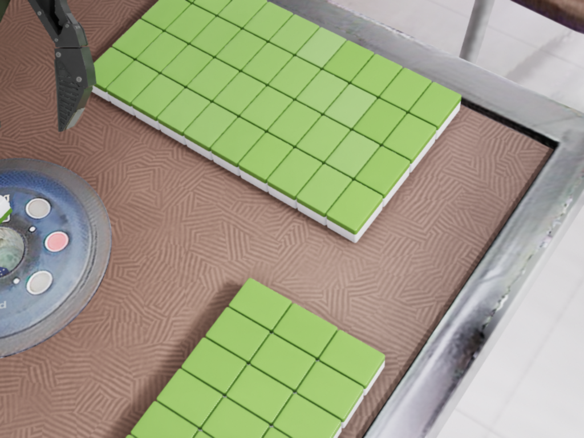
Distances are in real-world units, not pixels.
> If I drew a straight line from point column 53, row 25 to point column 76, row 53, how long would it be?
3.2cm
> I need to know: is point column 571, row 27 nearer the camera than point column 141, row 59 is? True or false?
False
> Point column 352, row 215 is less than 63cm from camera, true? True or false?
False
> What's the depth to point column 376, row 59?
104.1cm
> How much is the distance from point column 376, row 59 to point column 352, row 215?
20.3cm
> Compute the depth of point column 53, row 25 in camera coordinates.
84.7cm
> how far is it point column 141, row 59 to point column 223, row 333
35.3cm
